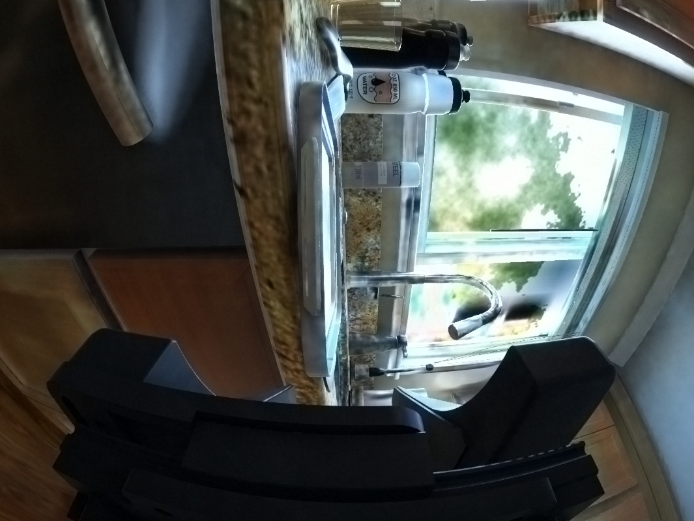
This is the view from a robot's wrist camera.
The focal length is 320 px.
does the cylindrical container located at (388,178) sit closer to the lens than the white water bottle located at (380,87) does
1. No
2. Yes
1

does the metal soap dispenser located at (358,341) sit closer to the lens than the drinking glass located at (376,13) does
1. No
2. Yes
1

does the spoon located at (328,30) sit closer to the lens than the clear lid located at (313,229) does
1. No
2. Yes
1

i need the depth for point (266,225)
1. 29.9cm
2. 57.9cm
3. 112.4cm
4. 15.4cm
4

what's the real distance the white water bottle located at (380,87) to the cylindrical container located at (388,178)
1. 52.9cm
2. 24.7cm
2

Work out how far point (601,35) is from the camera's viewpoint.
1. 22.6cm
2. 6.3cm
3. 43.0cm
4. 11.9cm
3

